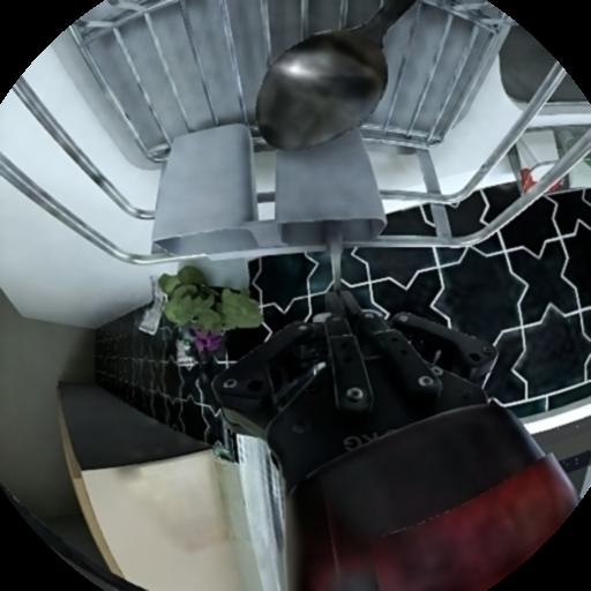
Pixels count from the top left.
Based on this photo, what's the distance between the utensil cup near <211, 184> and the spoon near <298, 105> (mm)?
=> That's roughly 77 mm.
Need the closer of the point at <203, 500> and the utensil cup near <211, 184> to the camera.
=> Looks like the utensil cup near <211, 184>.
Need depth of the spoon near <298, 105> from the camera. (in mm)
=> It's roughly 122 mm from the lens.
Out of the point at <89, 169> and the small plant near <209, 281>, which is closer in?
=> The point at <89, 169> is the nearer one.
